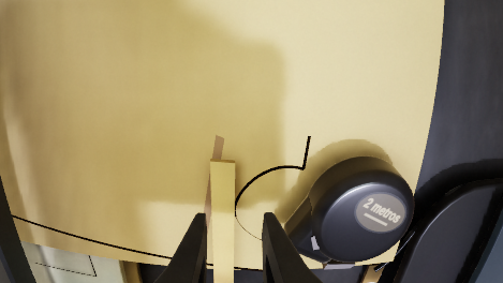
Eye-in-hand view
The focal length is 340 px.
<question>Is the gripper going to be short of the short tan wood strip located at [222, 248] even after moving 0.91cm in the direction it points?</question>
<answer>yes</answer>
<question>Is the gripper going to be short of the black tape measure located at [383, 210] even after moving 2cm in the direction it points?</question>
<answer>no</answer>
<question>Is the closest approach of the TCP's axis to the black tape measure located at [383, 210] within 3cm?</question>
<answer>no</answer>
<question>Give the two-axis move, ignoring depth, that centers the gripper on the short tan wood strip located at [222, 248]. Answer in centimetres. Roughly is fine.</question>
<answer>left 1cm, then down 5cm</answer>
